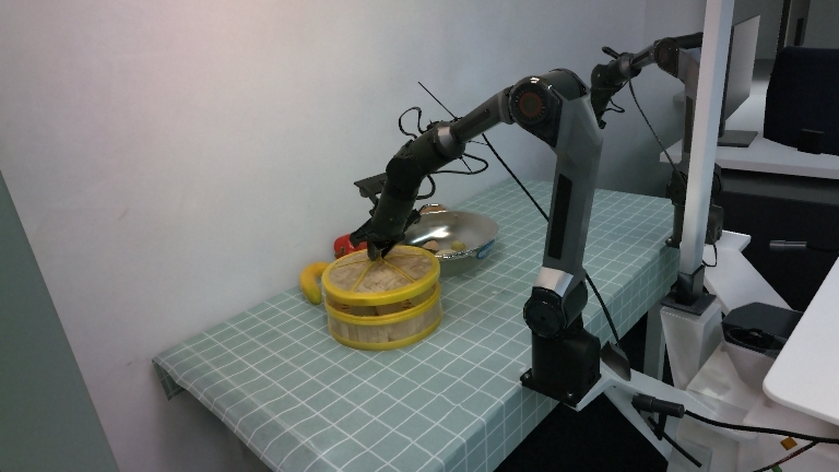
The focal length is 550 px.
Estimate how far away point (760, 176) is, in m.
1.836
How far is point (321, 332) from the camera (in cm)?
104.4
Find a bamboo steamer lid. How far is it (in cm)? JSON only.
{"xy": [349, 274], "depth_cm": 99.8}
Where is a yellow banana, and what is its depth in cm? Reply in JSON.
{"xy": [316, 271], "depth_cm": 123.7}
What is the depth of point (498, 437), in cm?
82.3
